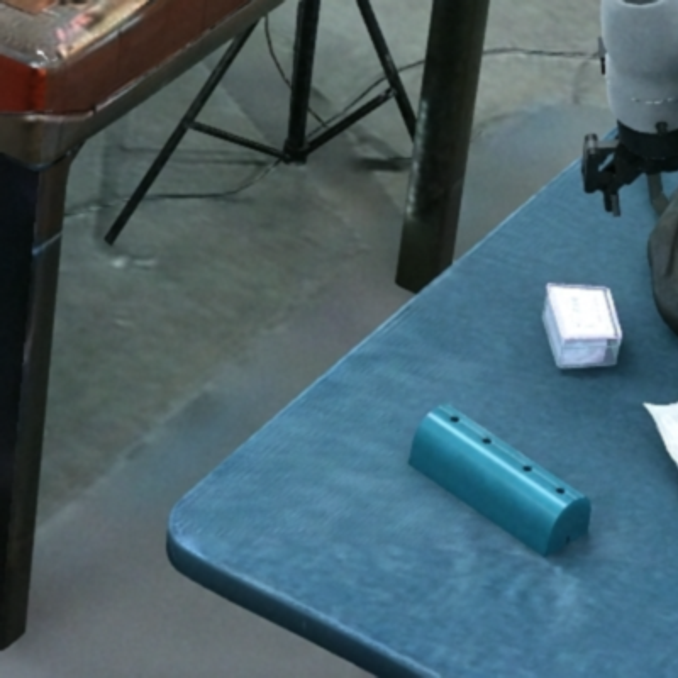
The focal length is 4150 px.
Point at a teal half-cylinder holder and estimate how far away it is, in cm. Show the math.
Position in the image: (487, 482)
Edge pixels: (418, 427), (579, 537)
Apparent size = √((579 − 418)² + (537 − 427)²) = 195 px
True size ≈ 17.9 cm
Depth = focal length × true size ÷ apparent size = 4150 × 17.9 ÷ 195 = 380.9 cm
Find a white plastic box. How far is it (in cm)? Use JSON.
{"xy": [575, 309], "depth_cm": 393.8}
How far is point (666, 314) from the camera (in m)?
3.966
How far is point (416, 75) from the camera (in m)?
5.770
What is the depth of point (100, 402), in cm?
506.2
